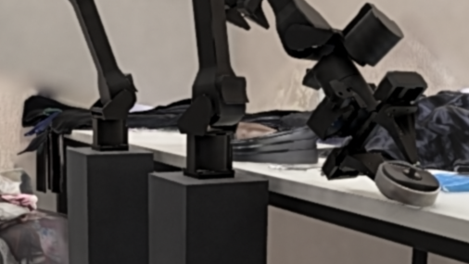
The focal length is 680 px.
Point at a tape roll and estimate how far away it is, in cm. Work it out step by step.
Pixel: (408, 184)
Endpoints: (376, 174), (438, 194)
Size in pixels = √((438 − 376)² + (194 − 174)²) = 65 px
True size ≈ 8.1 cm
Distance = focal length × true size / size in pixels = 680 × 8.1 / 65 = 84.7 cm
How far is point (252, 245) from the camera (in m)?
1.056
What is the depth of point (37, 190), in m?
2.226
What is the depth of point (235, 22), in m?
1.619
